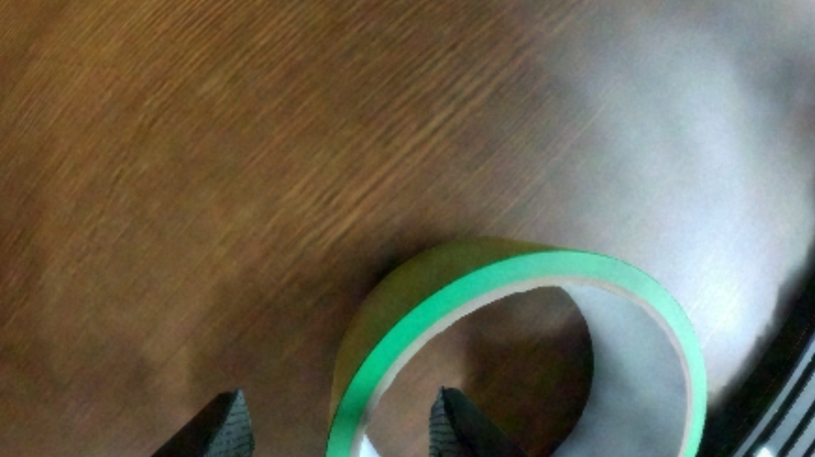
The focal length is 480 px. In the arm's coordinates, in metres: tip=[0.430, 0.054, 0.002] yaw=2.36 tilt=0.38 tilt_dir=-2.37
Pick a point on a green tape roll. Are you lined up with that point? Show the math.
Green tape roll: pixel (641, 360)
Spot straight below the gripper: (342, 350)
Error right in the picture ≈ 0.078 m
Error up in the picture ≈ -0.002 m
Picture right, in the arm's axes = (cos(yaw), sin(yaw)) = (cos(2.36), sin(2.36)) = (-0.710, 0.704)
Picture up, in the arm's axes = (-sin(yaw), cos(yaw)) = (-0.704, -0.710)
Move = error right × picture right + error up × picture up = 0.078 × (-0.710, 0.704) + (-0.002) × (-0.704, -0.710) = (-0.054, 0.056) m
Goal = tip + move = (0.430, 0.054) + (-0.054, 0.056) = (0.376, 0.110) m
Length of the move = √((-0.054)² + 0.056²) = 0.078 m
Lined up (within 0.02 m)? 0.078 ≥ 0.02, so no
